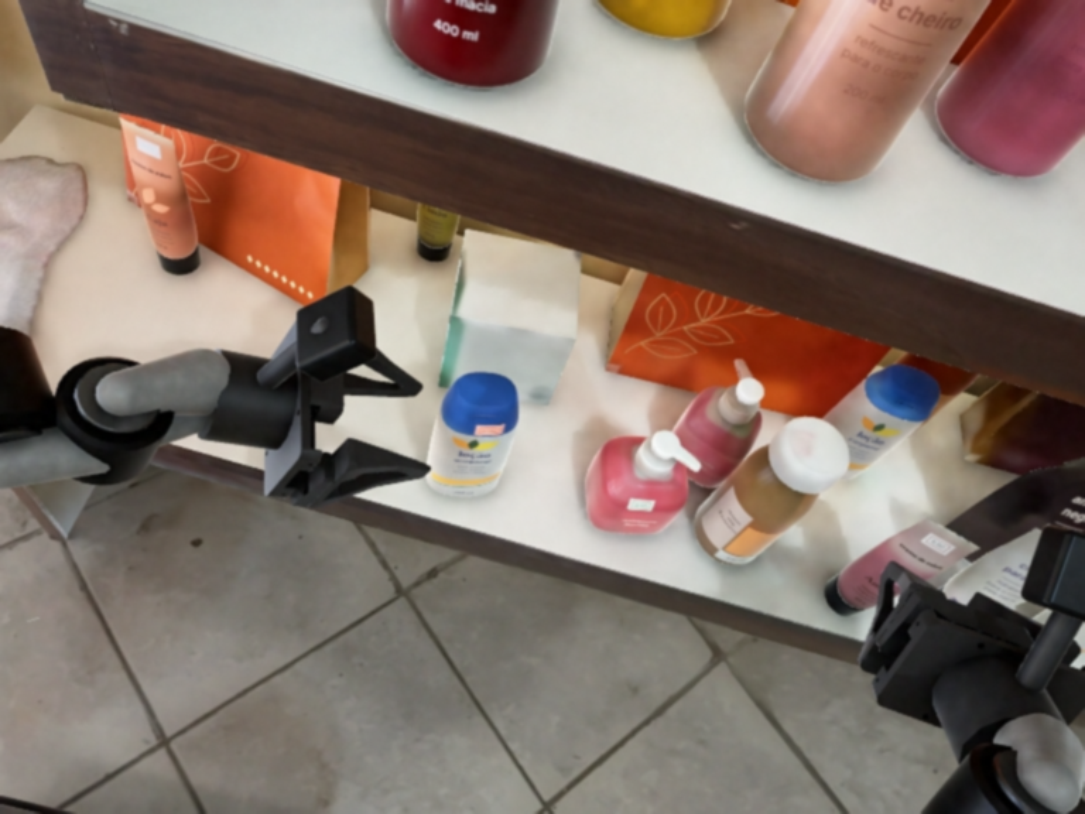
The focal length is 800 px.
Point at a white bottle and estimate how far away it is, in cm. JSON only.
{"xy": [483, 403], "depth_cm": 52.9}
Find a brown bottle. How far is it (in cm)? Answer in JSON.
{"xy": [735, 532], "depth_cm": 61.3}
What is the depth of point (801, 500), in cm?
56.3
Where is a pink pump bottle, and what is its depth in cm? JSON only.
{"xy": [630, 467], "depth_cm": 60.1}
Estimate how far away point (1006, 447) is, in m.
0.75
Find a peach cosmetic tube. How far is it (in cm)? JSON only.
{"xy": [175, 211], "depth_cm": 62.8}
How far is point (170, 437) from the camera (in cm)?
47.9
